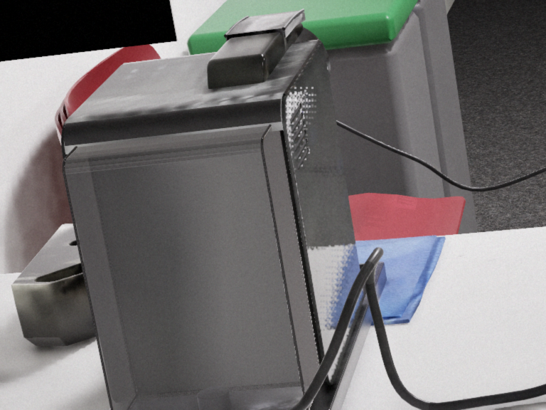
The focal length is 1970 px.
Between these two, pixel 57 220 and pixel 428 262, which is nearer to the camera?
pixel 428 262

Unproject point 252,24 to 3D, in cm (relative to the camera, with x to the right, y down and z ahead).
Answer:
(-1.6, -14.0, 152.3)

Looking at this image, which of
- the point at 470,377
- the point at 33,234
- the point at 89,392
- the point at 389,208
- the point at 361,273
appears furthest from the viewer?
the point at 389,208

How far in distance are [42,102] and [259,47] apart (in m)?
1.600

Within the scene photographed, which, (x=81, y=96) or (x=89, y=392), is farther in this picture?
(x=81, y=96)

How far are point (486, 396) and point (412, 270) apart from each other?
0.304 metres

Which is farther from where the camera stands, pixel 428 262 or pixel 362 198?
pixel 362 198

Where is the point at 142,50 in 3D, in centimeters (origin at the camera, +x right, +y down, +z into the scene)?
(-21.0, -24.8, 316.6)

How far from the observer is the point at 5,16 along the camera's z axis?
1.176 meters

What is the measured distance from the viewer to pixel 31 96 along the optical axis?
2964mm

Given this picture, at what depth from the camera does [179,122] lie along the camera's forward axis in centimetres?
137.2

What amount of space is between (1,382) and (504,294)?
16.44 inches

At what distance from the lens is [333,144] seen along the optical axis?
152.1 cm

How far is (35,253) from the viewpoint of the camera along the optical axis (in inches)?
114.99

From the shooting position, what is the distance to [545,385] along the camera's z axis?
139.0 cm

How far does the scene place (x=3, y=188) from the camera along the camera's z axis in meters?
2.823

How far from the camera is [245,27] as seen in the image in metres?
1.516

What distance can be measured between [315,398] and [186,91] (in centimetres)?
24.0

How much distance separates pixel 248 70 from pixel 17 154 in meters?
1.515

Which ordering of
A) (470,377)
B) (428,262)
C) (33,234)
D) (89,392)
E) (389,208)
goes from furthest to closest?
(389,208) > (33,234) > (428,262) > (89,392) > (470,377)

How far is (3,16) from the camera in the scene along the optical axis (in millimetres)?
1176

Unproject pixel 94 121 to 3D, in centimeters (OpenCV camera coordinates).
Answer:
(-12.7, -5.9, 139.1)

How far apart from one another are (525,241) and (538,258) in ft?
0.161
